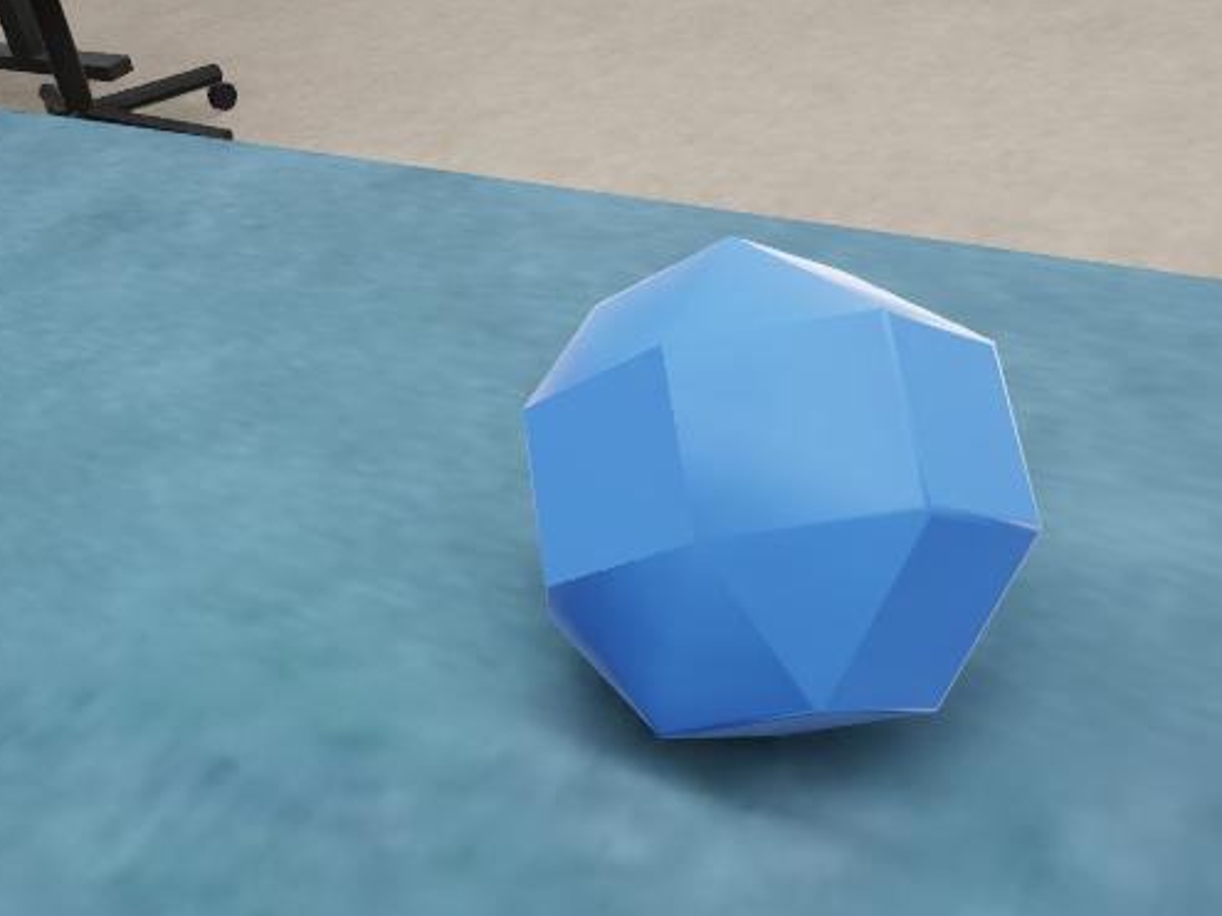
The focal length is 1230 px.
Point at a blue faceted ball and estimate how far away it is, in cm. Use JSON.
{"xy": [857, 490], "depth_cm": 14.2}
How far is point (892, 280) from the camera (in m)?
0.28
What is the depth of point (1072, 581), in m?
0.20
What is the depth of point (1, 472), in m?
0.27
